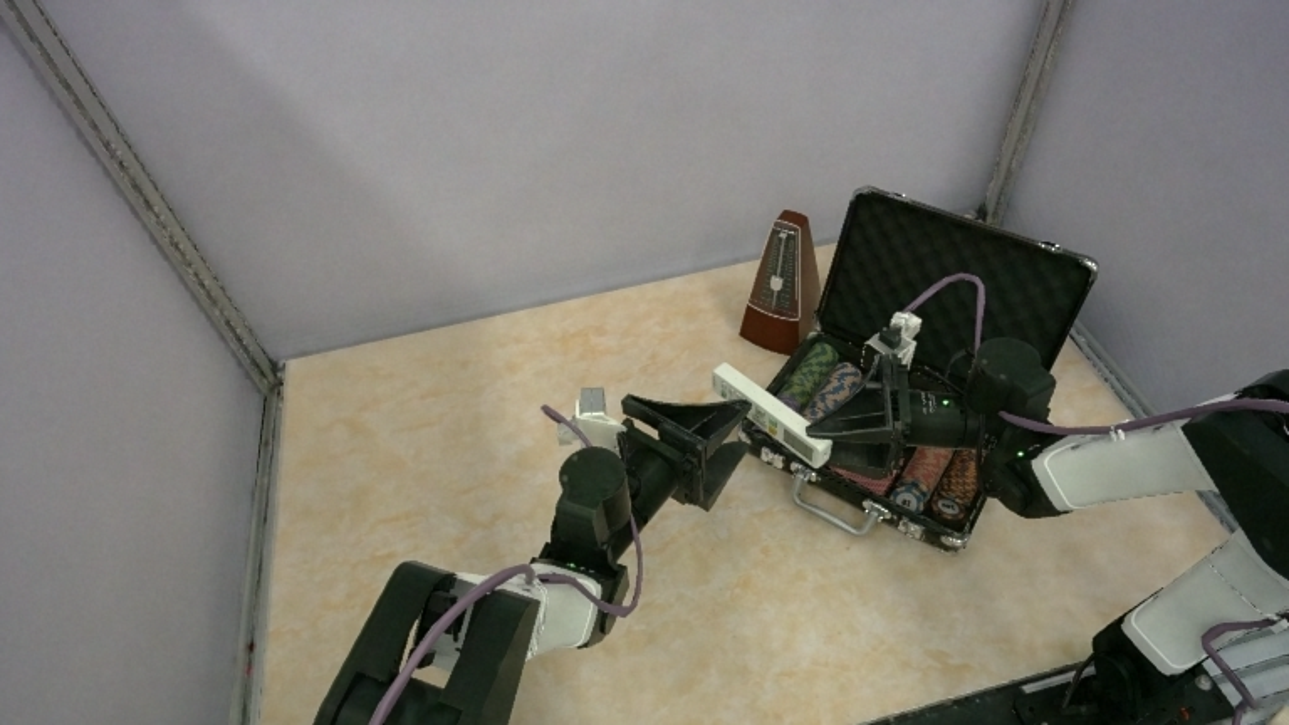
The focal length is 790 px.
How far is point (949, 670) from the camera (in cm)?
83.4
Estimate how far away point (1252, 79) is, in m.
0.846
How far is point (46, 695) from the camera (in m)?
0.638
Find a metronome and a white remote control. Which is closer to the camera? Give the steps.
Metronome: at (761, 331), depth: about 113.0 cm
White remote control: at (766, 405), depth: about 80.8 cm
Depths: 80.8 < 113.0
Answer: white remote control
